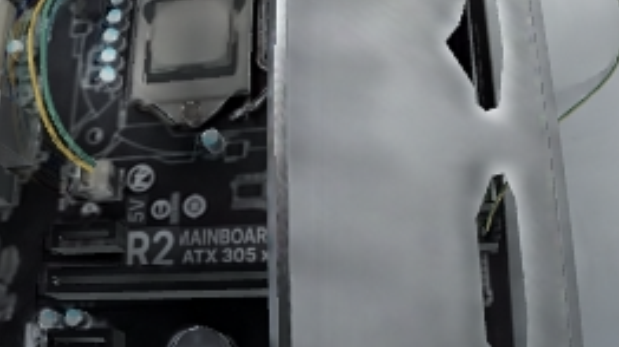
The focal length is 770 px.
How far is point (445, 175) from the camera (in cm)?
12.9
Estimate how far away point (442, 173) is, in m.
0.129
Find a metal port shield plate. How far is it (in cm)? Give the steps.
Pixel: (372, 208)
Opposite edges: (267, 160), (561, 150)
Size in pixels = sqrt((561 - 267)^2 + (160 - 150)^2) = 294 px
Actual size: about 5.0 cm
Depth = focal length * actual size / size in pixels = 770 * 5.0 / 294 = 13.1 cm
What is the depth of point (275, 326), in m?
0.122
